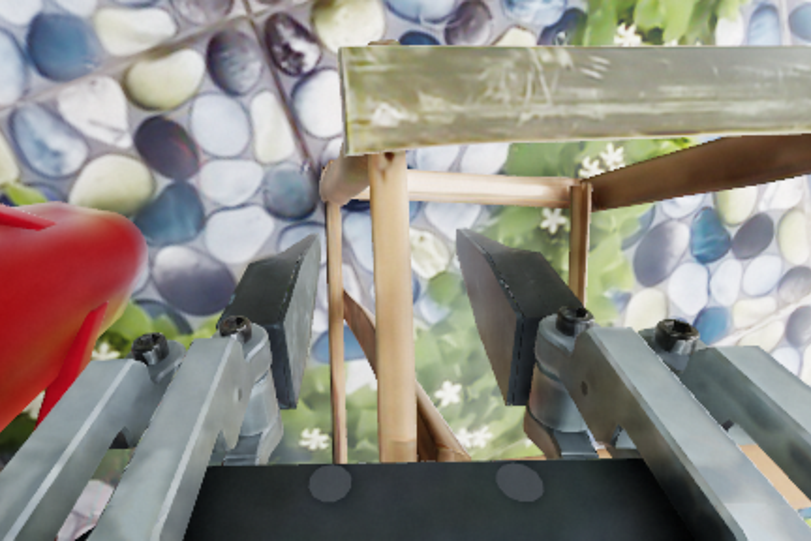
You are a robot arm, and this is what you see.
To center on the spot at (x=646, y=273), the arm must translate right.
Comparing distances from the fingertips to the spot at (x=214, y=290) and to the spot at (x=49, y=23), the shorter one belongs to the spot at (x=214, y=290).
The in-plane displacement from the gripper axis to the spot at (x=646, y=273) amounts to 24.2 cm right and 12.9 cm down.
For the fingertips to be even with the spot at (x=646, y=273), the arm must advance 24.0 cm.
